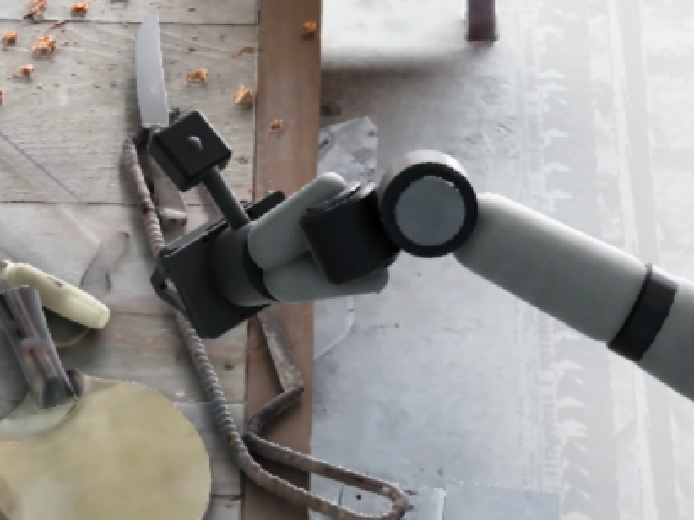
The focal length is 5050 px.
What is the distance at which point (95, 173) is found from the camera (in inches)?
146.23

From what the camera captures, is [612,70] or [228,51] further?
[612,70]

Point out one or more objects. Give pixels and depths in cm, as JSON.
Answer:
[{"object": "file", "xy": [14, 276], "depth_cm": 361.1}, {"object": "kitchen knife", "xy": [144, 71], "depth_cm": 377.2}, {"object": "long thin metal rod", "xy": [267, 323], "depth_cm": 359.6}]

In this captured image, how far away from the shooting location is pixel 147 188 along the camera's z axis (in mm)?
3703

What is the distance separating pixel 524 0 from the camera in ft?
17.291

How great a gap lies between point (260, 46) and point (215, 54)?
0.036 m

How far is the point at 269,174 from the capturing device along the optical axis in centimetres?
371.6

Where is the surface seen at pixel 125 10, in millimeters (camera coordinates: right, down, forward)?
(-169, -190, 3847)

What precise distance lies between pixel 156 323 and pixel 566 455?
1.255 metres

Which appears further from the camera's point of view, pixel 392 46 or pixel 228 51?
pixel 392 46

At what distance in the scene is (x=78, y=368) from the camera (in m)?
3.569

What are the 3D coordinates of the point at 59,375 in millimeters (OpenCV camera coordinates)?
(-201, 81, 3533)

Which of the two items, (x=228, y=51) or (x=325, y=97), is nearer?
(x=228, y=51)

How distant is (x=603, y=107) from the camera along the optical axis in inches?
202.91

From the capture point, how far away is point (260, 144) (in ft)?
12.268

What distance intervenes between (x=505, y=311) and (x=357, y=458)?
0.812 ft

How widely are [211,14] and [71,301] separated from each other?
34.9 cm

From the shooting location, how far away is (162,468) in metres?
3.488
